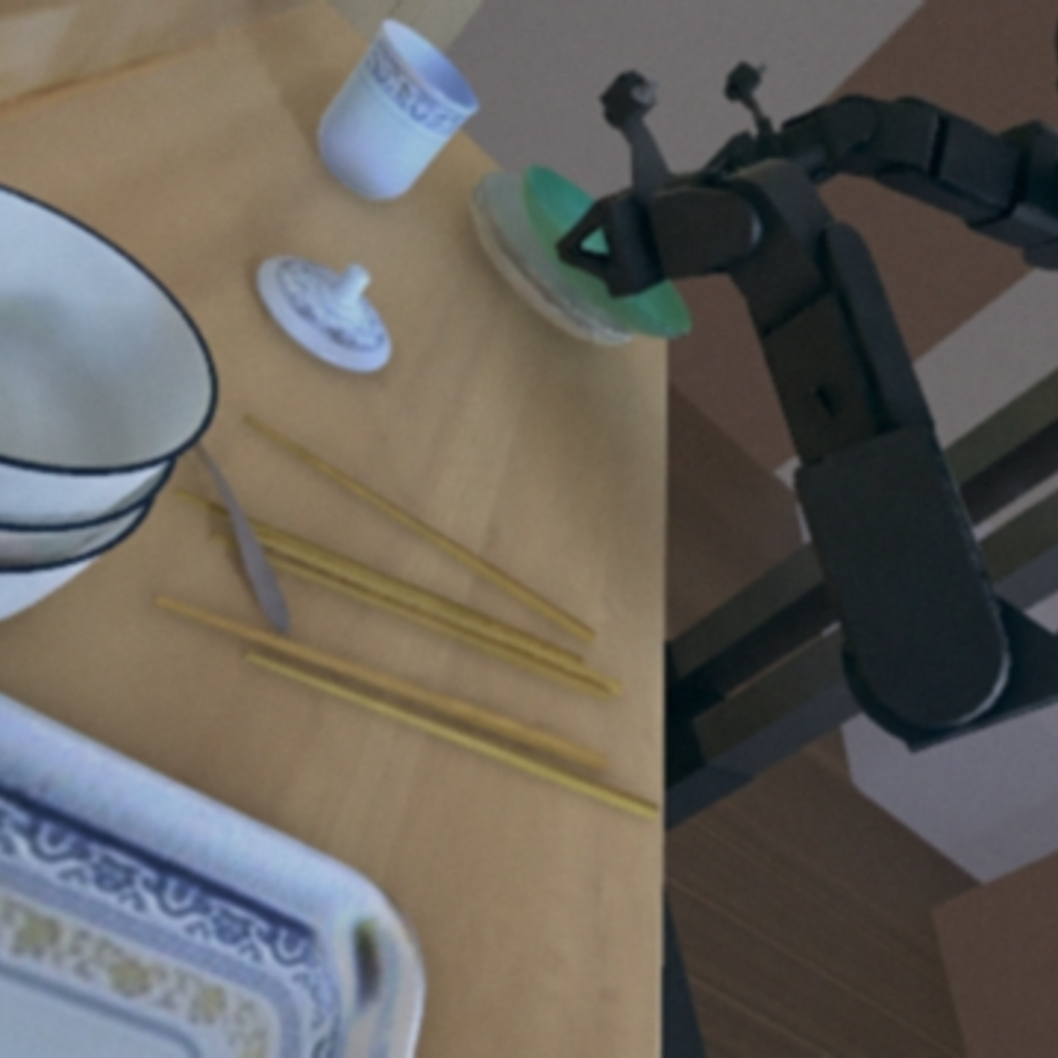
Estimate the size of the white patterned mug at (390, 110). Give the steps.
Actual size: about 12.6 cm
Opposite edges: (335, 175), (440, 53)
Size in pixels = sqrt((440 - 335)^2 + (175 - 53)^2) = 161 px
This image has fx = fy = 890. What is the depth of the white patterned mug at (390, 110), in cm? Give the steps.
Distance from the camera = focal length * actual size / size in pixels = 890 * 12.6 / 161 = 69.7 cm
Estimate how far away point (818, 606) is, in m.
0.854
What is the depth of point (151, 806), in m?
0.287
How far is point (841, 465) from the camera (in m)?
0.519
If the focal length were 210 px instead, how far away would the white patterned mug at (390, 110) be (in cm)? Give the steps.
Distance from the camera = focal length * actual size / size in pixels = 210 * 12.6 / 161 = 16.4 cm
